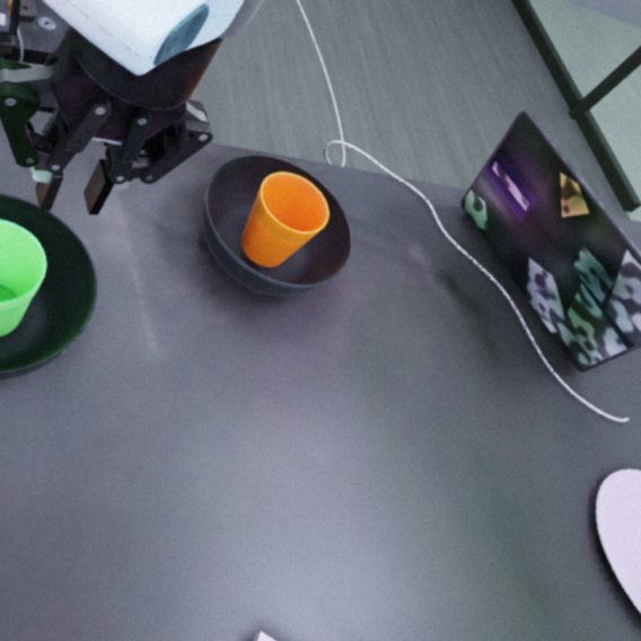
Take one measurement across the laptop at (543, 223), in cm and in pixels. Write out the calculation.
Physical span ≈ 28.4 cm
Endpoints: (492, 154), (637, 348)
Span in pixels = √((637 - 492)² + (348 - 154)²) = 242 px
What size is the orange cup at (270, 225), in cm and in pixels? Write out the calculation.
Physical span ≈ 10.4 cm
Endpoints: (244, 252), (313, 184)
Span in pixels = √((313 - 244)² + (252 - 184)²) = 97 px
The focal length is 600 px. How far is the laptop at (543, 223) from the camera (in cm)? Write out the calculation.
Depth = focal length × physical span / span in pixels = 600 × 28.4 / 242 = 70.4 cm
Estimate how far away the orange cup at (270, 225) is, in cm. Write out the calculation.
Depth = focal length × physical span / span in pixels = 600 × 10.4 / 97 = 64.3 cm
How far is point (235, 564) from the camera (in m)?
0.509
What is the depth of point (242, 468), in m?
0.553
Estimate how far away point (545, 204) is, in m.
0.700
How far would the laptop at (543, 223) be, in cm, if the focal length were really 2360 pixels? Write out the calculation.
Depth = focal length × physical span / span in pixels = 2360 × 28.4 / 242 = 277.0 cm
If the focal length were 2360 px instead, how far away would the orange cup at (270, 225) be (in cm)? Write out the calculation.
Depth = focal length × physical span / span in pixels = 2360 × 10.4 / 97 = 253.0 cm
